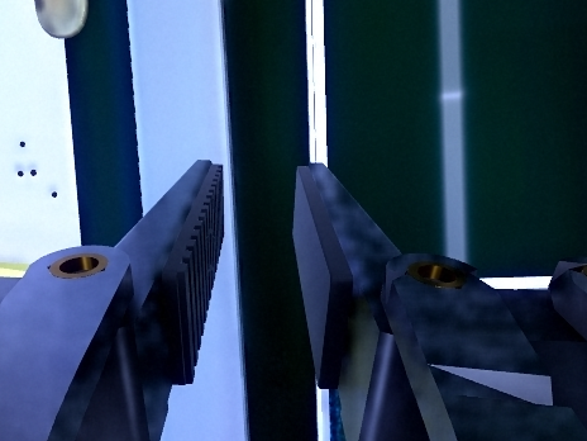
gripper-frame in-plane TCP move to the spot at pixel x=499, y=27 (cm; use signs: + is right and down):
9.8, -4.6
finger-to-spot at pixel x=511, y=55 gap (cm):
13.9
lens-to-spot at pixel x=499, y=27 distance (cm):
17.1
